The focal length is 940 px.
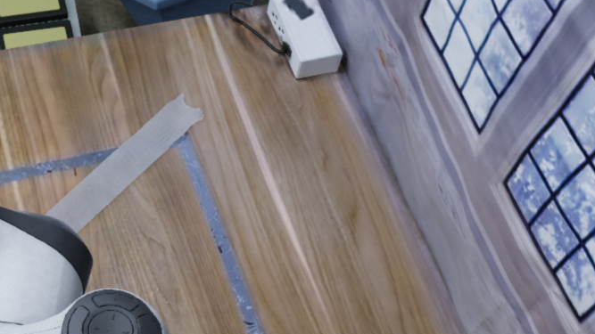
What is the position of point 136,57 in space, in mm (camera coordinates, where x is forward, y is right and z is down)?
(1425, -243, -166)

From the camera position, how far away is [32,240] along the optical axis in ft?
2.418

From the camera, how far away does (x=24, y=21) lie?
2.117 meters

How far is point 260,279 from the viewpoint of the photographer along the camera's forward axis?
1.258m

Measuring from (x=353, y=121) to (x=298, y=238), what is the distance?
222 millimetres

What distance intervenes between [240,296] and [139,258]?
144 mm

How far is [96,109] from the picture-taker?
1365mm

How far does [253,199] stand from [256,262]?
0.099m

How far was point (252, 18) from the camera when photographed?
1499mm

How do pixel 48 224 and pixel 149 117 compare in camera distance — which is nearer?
pixel 48 224

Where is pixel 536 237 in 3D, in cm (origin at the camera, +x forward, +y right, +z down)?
(99.0, 25.1, 7.4)

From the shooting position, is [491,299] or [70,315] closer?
[70,315]

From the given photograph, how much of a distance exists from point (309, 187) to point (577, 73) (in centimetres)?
54.4

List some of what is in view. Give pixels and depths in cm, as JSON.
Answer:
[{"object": "light grey strip", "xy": [68, 209], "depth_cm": 127.1}, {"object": "white power strip box", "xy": [292, 16], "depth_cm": 144.9}]

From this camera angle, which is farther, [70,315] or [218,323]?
[218,323]

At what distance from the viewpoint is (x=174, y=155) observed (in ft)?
4.403

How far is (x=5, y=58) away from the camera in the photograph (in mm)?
1389

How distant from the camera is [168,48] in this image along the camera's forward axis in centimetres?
144.2
